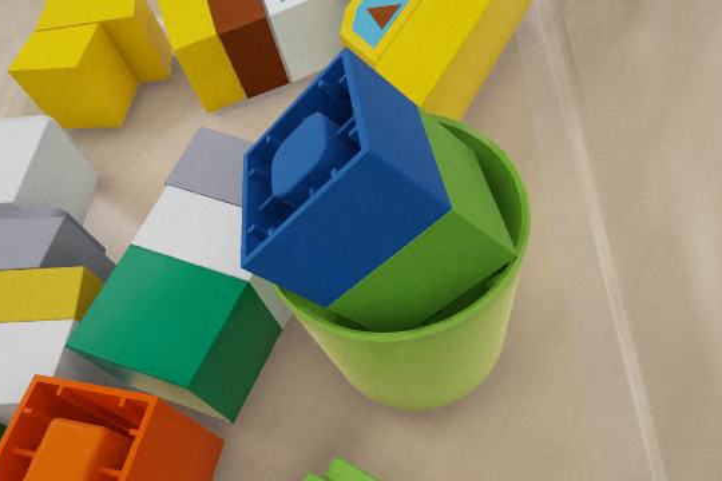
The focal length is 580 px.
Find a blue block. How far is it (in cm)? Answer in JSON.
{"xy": [342, 189], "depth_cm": 8.9}
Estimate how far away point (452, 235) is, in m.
0.10
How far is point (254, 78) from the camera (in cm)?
22.0
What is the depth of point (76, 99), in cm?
21.8
